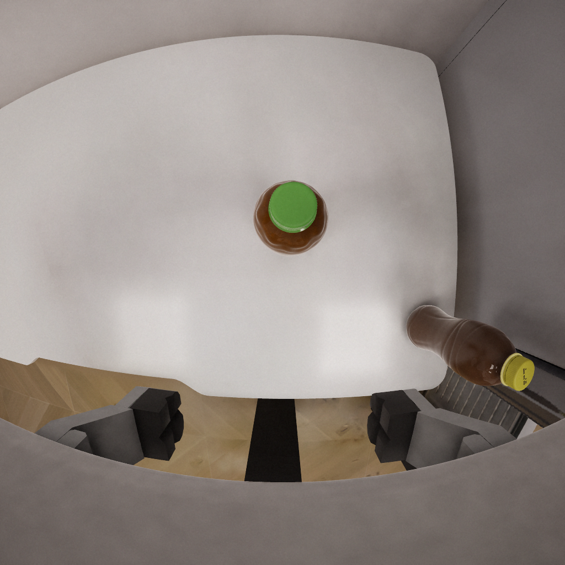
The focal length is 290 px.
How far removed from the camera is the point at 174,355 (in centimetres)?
40.2

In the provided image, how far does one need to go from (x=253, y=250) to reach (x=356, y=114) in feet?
0.855

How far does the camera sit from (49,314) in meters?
0.396

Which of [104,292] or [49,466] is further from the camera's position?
[104,292]

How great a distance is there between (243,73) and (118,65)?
0.250 meters

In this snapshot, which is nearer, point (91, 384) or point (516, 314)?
point (516, 314)

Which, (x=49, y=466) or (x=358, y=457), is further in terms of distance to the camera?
(x=358, y=457)

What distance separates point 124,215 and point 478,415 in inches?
43.48

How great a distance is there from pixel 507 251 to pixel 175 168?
0.483m

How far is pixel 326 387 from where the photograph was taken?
1.334 feet

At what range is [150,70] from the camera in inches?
14.21

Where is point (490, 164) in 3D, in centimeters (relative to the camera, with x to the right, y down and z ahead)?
(30.3, -17.2, 31.4)

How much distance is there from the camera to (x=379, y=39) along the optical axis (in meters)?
0.366

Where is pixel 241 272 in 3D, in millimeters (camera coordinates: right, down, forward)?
(-56, -14, 391)

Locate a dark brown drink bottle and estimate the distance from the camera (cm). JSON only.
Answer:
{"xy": [477, 353], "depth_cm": 22.4}

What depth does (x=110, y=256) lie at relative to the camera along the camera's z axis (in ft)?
1.274

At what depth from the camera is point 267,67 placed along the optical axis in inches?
14.32

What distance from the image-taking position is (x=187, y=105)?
1.210 ft
